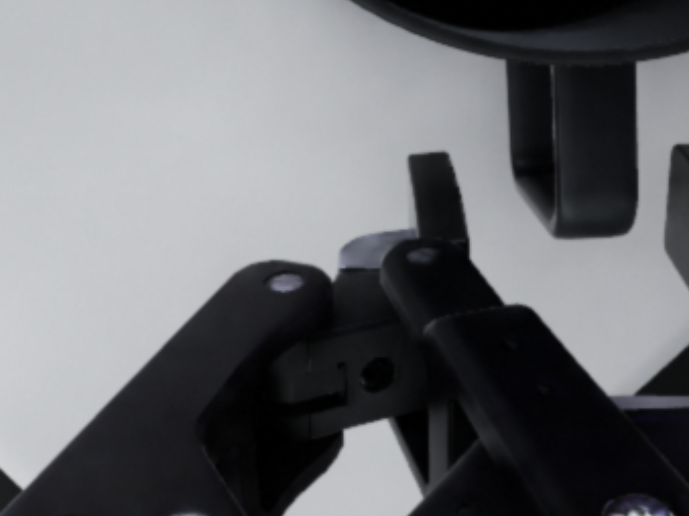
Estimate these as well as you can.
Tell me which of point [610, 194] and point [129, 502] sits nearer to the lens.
point [129, 502]
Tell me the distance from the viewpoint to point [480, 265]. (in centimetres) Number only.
23.3
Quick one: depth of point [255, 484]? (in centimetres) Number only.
11.1
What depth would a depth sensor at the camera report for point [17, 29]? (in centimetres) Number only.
22.3
